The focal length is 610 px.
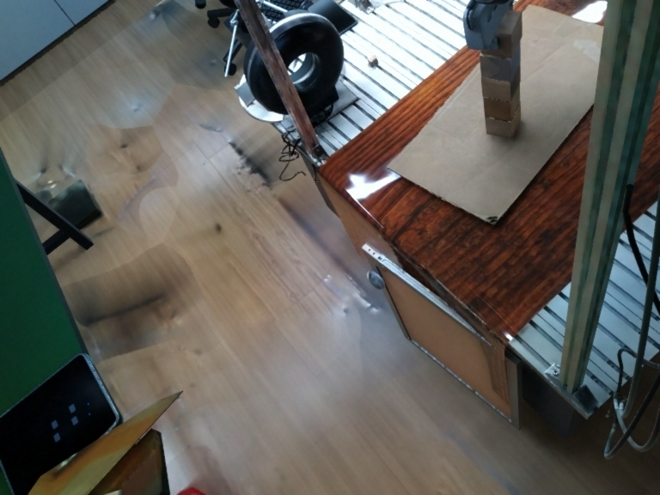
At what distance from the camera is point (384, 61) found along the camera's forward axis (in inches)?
62.28

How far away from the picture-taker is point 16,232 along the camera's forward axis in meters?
1.652

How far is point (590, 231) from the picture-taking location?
61.0 cm

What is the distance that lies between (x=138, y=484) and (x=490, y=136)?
3.389ft

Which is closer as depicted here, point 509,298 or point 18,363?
point 509,298

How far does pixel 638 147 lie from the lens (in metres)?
0.482

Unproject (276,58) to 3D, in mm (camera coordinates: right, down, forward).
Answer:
(-109, -381, 1236)

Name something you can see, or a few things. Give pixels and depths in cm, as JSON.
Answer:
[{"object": "wooden block", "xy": [498, 111], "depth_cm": 129.6}]

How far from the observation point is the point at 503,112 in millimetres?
1290

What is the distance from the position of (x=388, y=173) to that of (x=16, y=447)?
3.315 ft

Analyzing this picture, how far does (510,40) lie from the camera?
1.117m

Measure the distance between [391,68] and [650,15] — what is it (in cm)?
125.4

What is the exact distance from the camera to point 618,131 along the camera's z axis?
0.450 metres

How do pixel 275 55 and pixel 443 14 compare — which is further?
pixel 443 14

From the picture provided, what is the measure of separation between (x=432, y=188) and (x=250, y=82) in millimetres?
486

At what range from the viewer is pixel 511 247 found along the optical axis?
48.86 inches

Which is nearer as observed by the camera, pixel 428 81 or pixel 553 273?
pixel 553 273

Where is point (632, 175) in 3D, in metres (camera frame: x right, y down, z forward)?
(0.257, -0.061, 0.518)
